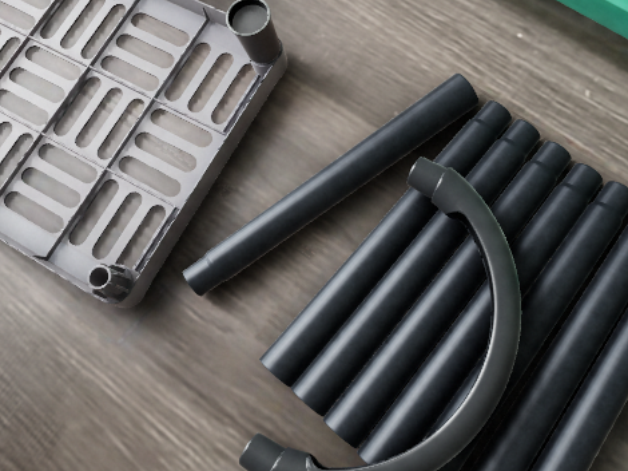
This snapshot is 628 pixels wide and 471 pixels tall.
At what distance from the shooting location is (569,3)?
38.2 centimetres

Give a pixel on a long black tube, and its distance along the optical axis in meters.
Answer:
(460, 98), 0.406 meters

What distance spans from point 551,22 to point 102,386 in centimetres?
37.0

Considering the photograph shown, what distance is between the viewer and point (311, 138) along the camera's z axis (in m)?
0.44

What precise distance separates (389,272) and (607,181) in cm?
14.6

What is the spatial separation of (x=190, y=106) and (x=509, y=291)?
249mm

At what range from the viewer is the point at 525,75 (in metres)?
0.43

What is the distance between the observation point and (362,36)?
455 mm

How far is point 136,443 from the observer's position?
0.41 meters

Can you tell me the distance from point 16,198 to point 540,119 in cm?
35.2

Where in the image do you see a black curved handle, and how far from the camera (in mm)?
[266, 460], 352 mm

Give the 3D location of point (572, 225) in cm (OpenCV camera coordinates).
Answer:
(15.1, -0.7, 38.3)

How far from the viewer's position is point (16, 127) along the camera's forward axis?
479mm

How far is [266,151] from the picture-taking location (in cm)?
44.5

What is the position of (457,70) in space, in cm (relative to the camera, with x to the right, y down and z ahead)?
(9.7, -11.1, 43.6)

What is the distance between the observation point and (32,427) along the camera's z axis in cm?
42.5
